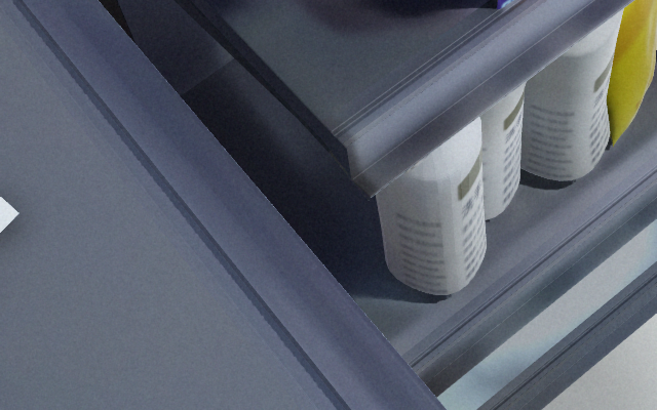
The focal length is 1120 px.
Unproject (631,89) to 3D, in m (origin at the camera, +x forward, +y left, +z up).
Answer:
(0.997, -0.270, 0.103)

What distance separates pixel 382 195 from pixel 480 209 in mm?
96

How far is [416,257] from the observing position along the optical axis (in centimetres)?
93.2

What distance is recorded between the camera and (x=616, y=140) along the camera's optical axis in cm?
103.8

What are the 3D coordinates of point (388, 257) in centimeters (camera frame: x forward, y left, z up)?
(97.3, -5.2, -4.6)

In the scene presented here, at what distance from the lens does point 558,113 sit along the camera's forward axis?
36.64 inches

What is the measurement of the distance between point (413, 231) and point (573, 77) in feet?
0.572

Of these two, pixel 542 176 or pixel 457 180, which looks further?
pixel 542 176

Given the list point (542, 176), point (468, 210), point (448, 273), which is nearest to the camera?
point (468, 210)

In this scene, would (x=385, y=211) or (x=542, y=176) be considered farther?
(x=542, y=176)

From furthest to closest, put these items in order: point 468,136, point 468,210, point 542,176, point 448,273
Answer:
point 542,176 → point 448,273 → point 468,210 → point 468,136

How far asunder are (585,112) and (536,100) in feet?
0.141

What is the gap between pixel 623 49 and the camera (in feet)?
3.133

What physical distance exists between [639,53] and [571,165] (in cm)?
11.3

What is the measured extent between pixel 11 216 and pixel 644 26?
69.3 cm

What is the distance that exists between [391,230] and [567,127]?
177 millimetres

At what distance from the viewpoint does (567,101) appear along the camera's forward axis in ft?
2.995

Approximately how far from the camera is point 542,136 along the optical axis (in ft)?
3.200

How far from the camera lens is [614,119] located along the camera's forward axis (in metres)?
1.013

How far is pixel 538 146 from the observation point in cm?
98.9

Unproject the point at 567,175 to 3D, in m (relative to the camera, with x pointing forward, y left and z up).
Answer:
(1.010, -0.215, 0.026)

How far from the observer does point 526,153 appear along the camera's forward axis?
1007 mm
